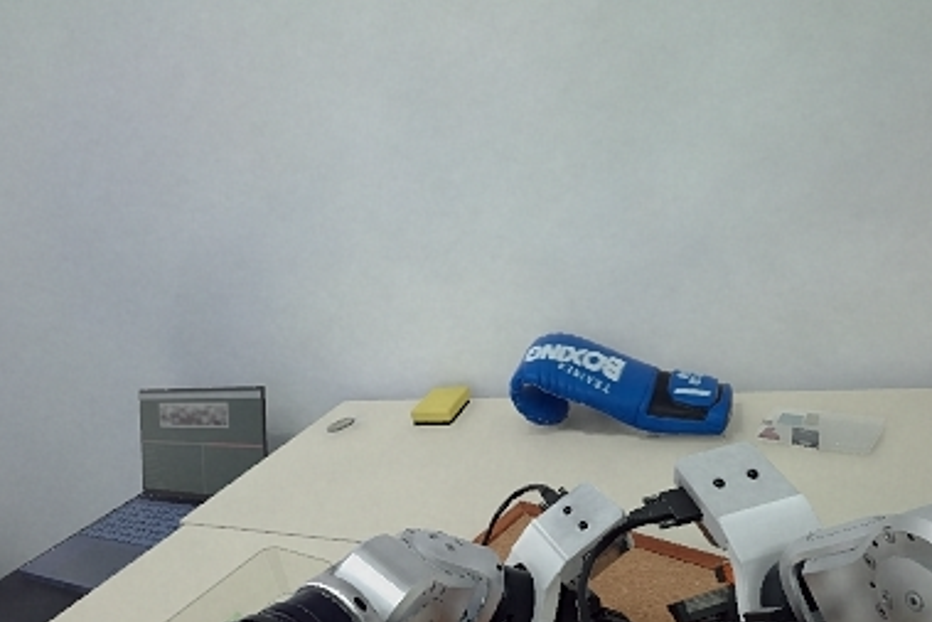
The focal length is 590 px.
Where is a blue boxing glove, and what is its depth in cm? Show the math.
Pixel: (620, 382)
Opposite edges: (514, 375), (732, 393)
Size in pixels = sqrt((732 - 514)^2 + (393 - 375)^2) = 219 px
Real size: about 27.1 cm
Distance = focal length * real size / size in pixels = 590 * 27.1 / 219 = 73.0 cm
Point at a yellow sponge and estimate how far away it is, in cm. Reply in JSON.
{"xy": [426, 411], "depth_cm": 92.6}
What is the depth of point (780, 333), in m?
0.78
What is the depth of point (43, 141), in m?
1.21
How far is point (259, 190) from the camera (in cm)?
103.1
